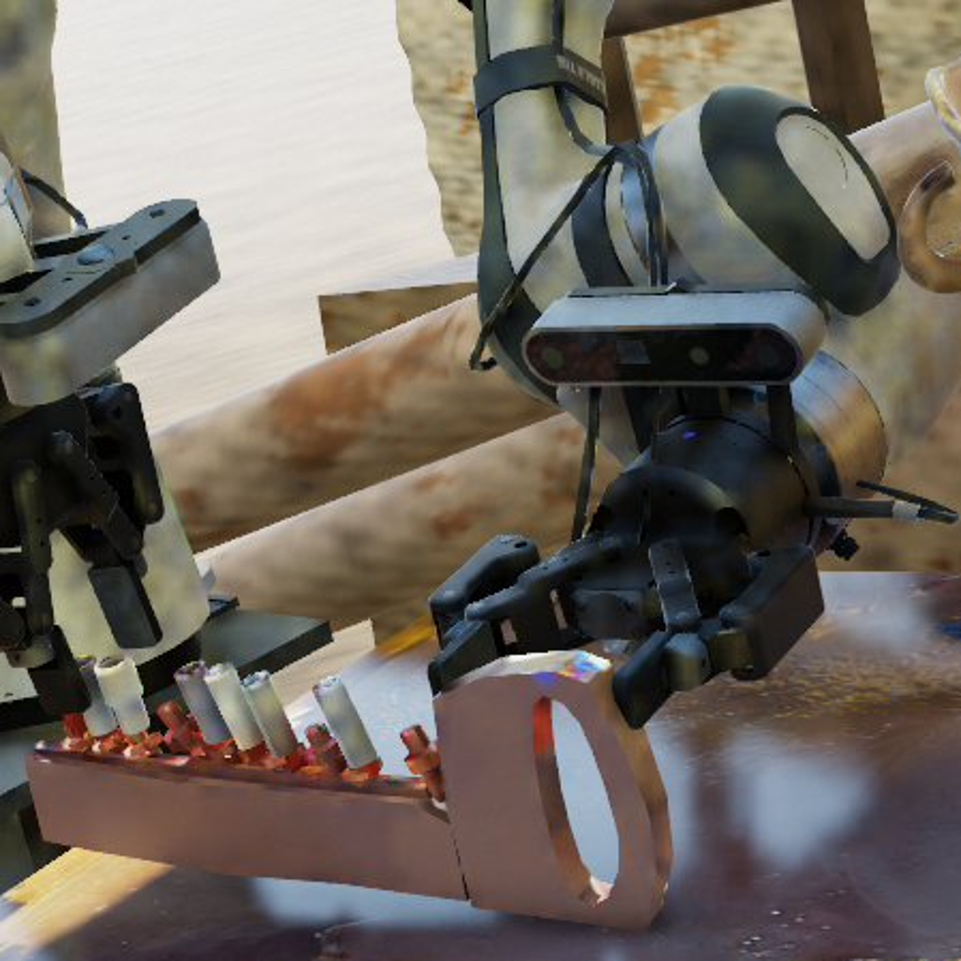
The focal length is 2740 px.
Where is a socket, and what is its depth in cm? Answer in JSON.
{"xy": [195, 685], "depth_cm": 108.3}
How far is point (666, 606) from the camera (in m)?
1.01
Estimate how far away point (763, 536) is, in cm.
106.0
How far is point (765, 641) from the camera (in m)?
0.99
